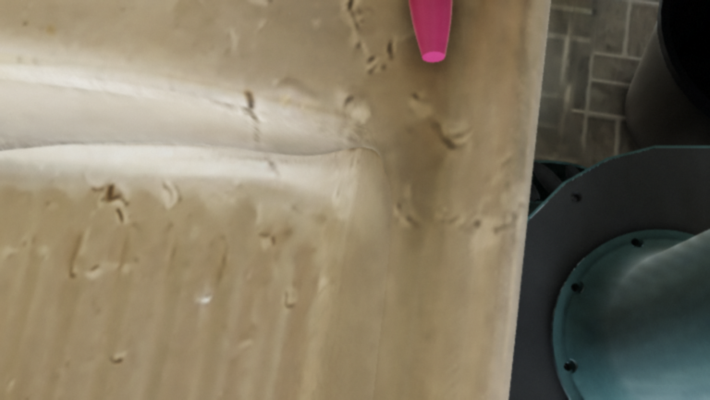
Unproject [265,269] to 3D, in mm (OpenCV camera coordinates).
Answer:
(-31, 24, 273)

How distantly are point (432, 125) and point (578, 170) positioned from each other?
2.734ft

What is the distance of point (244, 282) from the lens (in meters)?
0.28

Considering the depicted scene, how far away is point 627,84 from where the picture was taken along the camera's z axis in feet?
4.03

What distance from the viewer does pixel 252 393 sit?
26.0 cm

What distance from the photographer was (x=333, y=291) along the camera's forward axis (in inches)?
9.83

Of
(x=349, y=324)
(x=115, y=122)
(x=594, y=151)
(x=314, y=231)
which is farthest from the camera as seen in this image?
(x=594, y=151)

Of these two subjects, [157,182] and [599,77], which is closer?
[157,182]

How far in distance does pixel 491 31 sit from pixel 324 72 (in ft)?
0.18

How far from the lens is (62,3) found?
266mm

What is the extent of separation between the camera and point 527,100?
9.14 inches

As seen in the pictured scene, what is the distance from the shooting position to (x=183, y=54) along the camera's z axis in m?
0.26

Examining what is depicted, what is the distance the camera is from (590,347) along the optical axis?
81.2cm

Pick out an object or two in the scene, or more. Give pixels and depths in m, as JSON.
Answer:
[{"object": "pink toothbrush", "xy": [434, 34], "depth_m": 0.234}]

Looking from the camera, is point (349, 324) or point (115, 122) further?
point (115, 122)

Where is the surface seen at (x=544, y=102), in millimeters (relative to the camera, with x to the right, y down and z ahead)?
(297, -153, 1224)

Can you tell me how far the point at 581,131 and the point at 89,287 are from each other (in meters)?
1.03

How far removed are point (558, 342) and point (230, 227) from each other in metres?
0.64
